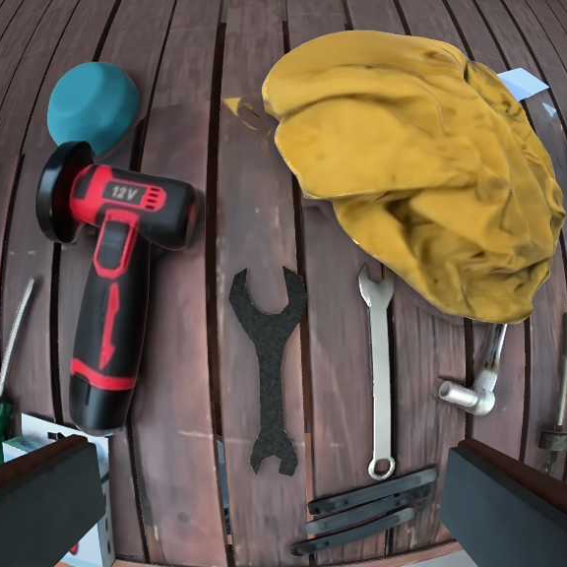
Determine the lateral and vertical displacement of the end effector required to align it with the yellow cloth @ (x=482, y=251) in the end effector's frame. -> Right: 14.4 cm / up: 8.5 cm
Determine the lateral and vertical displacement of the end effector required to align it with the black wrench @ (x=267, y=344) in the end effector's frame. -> Left: 1.0 cm / up: 2.1 cm
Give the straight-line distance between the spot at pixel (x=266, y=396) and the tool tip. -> 17.8 cm
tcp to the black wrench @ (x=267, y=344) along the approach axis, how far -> 17.8 cm
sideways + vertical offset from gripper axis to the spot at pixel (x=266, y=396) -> Left: 1.1 cm / down: 1.9 cm
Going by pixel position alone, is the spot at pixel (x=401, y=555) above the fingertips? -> No
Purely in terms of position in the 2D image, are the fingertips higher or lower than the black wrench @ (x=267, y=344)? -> Lower
